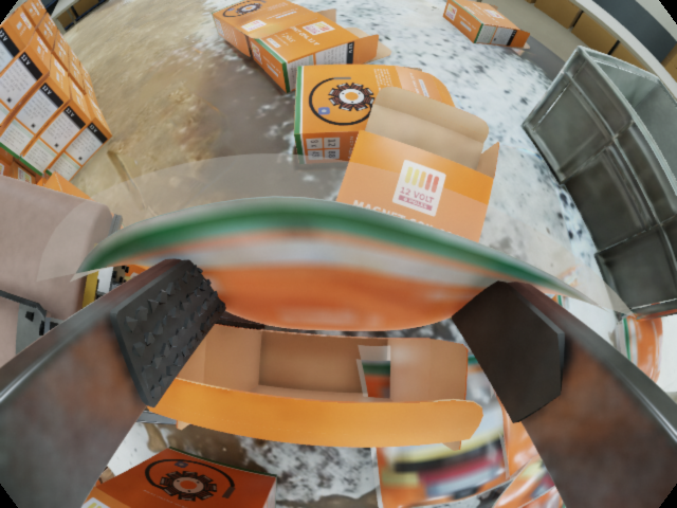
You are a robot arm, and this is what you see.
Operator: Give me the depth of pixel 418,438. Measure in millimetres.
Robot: ~66 mm
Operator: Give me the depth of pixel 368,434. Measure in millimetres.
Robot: ~64 mm
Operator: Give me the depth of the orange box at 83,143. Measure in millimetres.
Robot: ~251 mm
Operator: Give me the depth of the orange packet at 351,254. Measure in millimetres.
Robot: ~72 mm
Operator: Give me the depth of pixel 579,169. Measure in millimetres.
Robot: ~235 mm
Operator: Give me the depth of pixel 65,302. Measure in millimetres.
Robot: ~82 mm
